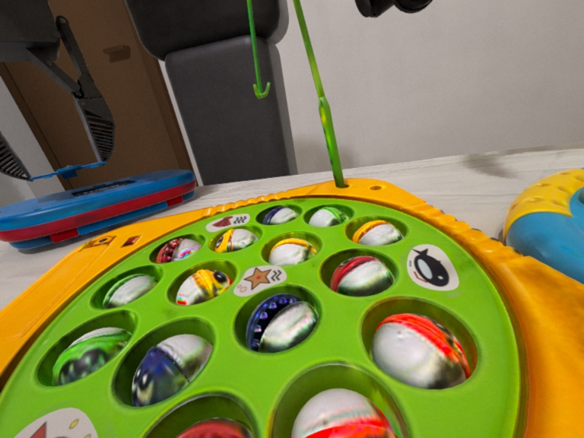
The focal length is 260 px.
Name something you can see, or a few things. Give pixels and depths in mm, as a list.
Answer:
- green fishing rod (318, 87): 121 mm
- blue battery cover (69, 169): 229 mm
- toy fish (285, 321): 64 mm

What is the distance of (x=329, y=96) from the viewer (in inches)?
47.38

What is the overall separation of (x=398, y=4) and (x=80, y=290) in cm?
57.7

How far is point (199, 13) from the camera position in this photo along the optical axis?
363 millimetres

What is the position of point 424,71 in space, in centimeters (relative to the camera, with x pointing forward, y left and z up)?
(110.2, -57.1, 63.6)

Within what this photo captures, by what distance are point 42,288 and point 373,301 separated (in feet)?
0.407

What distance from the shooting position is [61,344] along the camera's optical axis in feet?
0.249

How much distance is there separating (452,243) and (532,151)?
27.6 cm

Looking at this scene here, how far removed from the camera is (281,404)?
0.167 ft

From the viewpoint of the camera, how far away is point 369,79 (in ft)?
3.768

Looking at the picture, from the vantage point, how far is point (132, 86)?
51.24 inches

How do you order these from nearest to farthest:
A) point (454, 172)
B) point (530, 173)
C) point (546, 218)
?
point (546, 218)
point (530, 173)
point (454, 172)

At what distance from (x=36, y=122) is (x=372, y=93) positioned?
1863 mm

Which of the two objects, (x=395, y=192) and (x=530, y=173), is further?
(x=530, y=173)

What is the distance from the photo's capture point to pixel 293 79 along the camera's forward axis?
1196mm

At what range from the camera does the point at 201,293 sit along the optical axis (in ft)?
0.274

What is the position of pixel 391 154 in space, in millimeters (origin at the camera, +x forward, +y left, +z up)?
(1278, -495, 320)

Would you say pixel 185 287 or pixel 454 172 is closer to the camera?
pixel 185 287
